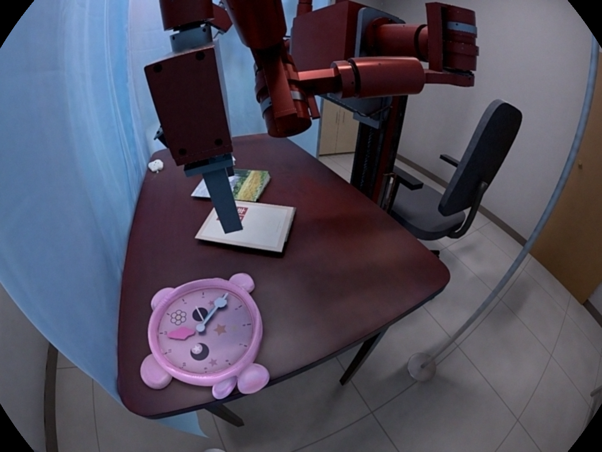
By my estimate, the spot at (371,246) is 18.9 inches from the camera.
Seen from the camera, the spot at (306,12) lies further off than the pink clock near (226,326) by about 15.5 inches.
The spot at (510,295) appears at a camera distance of 48.1 inches.
Of the office chair near (426,223) and the spot at (399,119), the one sitting further away is the office chair near (426,223).
